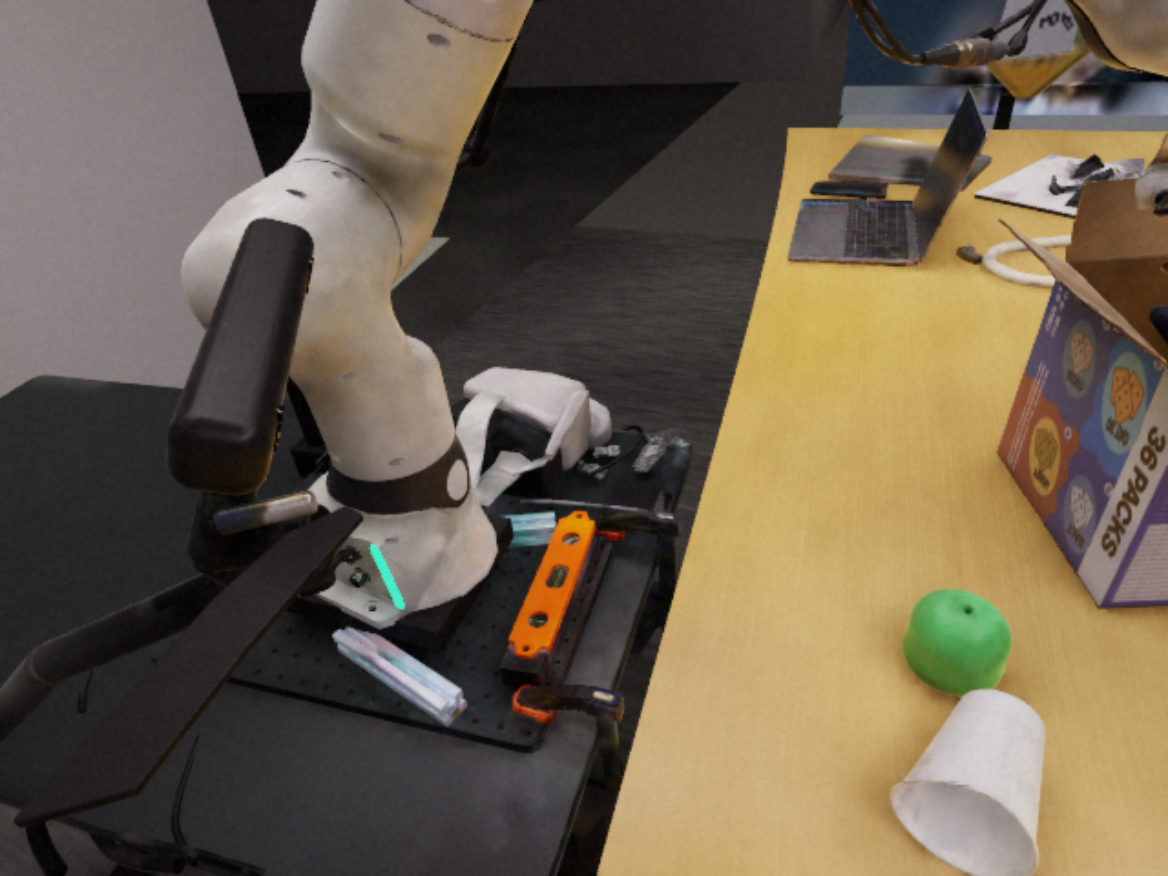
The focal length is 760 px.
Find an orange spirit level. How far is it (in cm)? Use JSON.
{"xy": [548, 623], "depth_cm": 69.9}
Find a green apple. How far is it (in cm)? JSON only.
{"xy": [949, 621], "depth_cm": 61.3}
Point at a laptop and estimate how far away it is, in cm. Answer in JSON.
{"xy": [844, 241], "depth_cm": 139.8}
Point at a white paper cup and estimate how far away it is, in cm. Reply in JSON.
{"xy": [990, 772], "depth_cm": 49.7}
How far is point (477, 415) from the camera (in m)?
0.91
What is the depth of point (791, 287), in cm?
128.9
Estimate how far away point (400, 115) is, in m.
0.44
